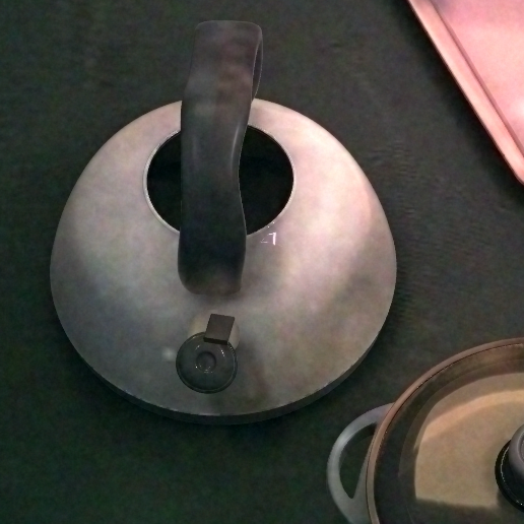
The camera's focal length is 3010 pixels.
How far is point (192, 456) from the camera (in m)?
1.08
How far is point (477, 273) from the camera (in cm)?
112.6
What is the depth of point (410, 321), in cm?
111.4
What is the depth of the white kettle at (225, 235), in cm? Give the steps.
Physical span ≈ 12.1 cm
Edge pixels: (73, 345), (346, 149)
Apparent span = √((346 - 73)² + (345 - 149)²) = 336 px
Distance from the camera = focal length × physical span / apparent span = 3010 × 12.1 / 336 = 108.4 cm
